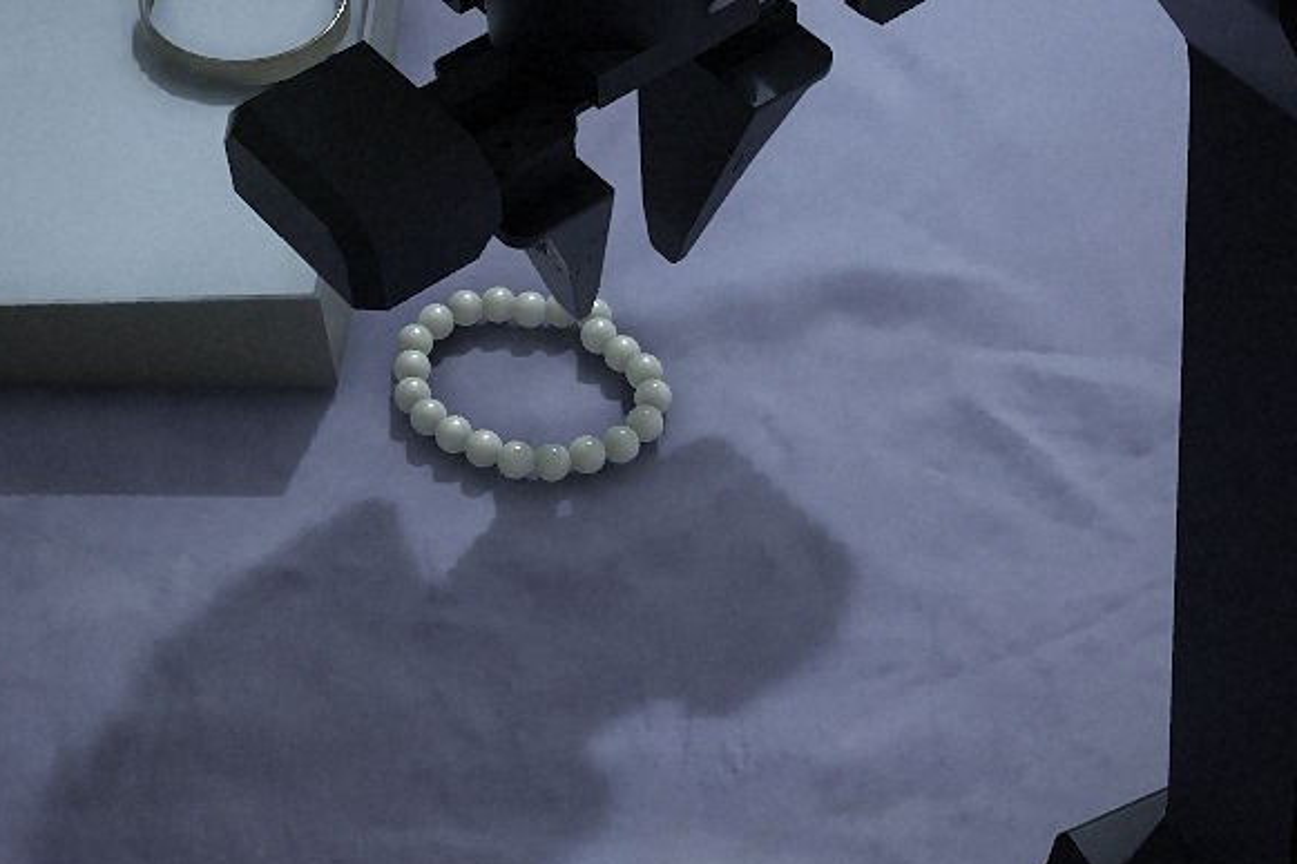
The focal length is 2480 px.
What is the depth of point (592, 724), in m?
0.616
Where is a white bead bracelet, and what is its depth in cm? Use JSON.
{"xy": [639, 367], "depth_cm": 67.8}
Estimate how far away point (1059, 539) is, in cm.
64.6
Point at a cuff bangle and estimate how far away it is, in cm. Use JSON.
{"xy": [333, 36], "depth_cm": 77.4}
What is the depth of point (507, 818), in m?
0.600
